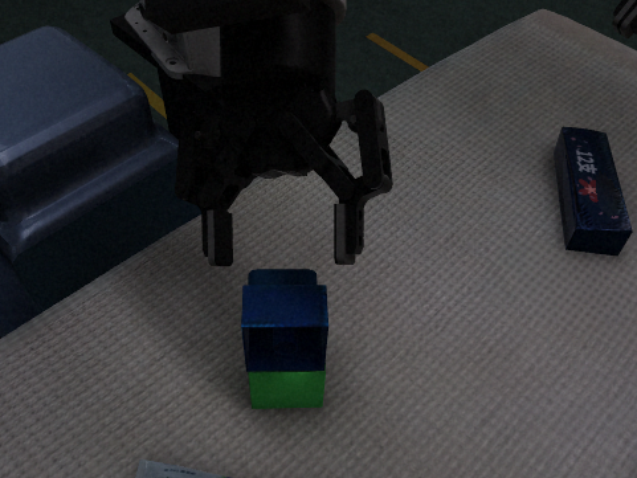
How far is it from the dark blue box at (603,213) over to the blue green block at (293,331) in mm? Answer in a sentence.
Measured in 3D, the distance from the dark blue box at (603,213) to the blue green block at (293,331) is 388 mm.

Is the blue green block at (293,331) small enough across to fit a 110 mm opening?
yes

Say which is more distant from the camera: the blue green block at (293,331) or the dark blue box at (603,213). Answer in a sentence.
In terms of distance to the camera, between the blue green block at (293,331) and the dark blue box at (603,213) the larger belongs to the dark blue box.

